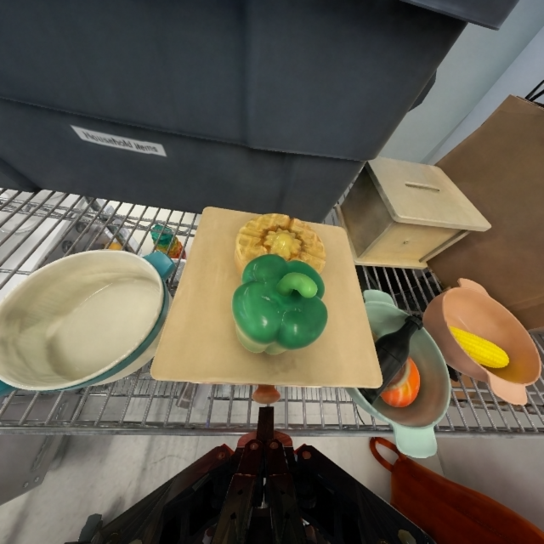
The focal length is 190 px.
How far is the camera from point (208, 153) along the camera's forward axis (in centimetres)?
20.4

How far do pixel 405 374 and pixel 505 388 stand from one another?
4.09 inches

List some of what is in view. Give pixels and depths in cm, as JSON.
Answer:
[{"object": "plain wooden box", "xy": [401, 234], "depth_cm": 27.9}, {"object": "green bell pepper", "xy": [273, 312], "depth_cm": 7.8}]

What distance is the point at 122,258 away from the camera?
204 millimetres

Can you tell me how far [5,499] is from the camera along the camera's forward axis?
0.46 meters

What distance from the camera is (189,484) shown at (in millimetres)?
89

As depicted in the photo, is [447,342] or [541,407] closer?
[447,342]

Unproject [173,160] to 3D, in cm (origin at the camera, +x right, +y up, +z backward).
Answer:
(-11.3, 12.9, -21.5)

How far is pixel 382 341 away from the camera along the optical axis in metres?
0.20

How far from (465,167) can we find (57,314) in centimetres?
65.1

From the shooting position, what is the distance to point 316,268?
0.14 meters

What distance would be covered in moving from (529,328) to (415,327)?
0.19 metres

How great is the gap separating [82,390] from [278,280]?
2.963 feet

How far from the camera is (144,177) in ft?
0.80

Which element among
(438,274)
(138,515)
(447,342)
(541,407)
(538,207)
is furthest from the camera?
(541,407)

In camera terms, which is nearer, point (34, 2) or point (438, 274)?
point (34, 2)

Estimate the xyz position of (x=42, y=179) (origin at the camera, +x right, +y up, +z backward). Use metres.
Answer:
(-0.330, 0.132, -0.267)

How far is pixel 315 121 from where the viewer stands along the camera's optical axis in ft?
0.56
